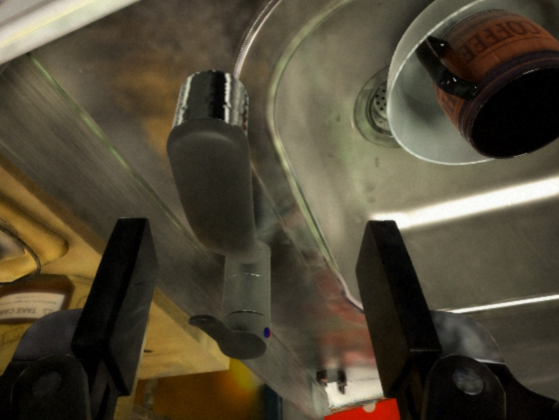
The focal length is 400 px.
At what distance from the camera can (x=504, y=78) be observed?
11.88 inches

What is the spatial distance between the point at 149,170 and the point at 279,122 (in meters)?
0.110

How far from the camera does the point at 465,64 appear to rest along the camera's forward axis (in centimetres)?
33.2

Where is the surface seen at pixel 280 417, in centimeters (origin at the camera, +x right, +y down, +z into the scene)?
(0.3, 58.8, 113.3)

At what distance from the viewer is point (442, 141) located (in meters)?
0.438

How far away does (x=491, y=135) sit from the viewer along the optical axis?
38.2 centimetres

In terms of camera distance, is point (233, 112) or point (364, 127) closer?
point (233, 112)

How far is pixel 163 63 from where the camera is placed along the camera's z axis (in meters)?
0.242

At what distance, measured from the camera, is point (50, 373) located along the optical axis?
0.066 m

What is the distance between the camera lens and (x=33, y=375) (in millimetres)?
66

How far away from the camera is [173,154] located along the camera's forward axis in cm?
11.2

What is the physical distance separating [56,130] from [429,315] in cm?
24.4

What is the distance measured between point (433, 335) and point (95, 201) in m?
0.241

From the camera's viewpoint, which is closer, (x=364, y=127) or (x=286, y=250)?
(x=286, y=250)

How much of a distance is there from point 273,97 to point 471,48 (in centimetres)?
18.4

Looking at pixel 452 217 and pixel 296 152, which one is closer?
pixel 296 152

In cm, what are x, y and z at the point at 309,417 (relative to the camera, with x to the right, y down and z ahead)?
(4.7, 32.3, 62.5)
